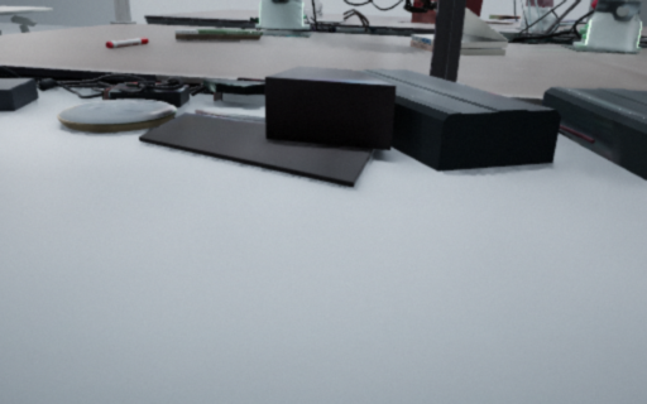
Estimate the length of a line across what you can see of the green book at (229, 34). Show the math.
Real size ≈ 23.8 cm
Opposite edges: (175, 34), (262, 34)
Size in pixels = 262 - 175 = 87 px
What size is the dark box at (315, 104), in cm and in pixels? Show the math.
Real size ≈ 13.0 cm
Opposite edges: (265, 100), (394, 112)
Size in pixels = sqrt((394 - 265)^2 + (112 - 100)^2) = 130 px
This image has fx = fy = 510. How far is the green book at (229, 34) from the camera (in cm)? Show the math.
Depth = focal length * real size / size in pixels = 510 * 23.8 / 87 = 139.5 cm
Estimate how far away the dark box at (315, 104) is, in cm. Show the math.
Depth = focal length * real size / size in pixels = 510 * 13.0 / 130 = 51.0 cm
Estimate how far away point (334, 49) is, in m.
1.317
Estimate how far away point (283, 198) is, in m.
0.397
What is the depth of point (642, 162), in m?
0.463
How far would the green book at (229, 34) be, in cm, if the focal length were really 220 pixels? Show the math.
Depth = focal length * real size / size in pixels = 220 * 23.8 / 87 = 60.2 cm
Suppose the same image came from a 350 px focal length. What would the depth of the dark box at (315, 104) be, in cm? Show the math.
Depth = focal length * real size / size in pixels = 350 * 13.0 / 130 = 35.0 cm
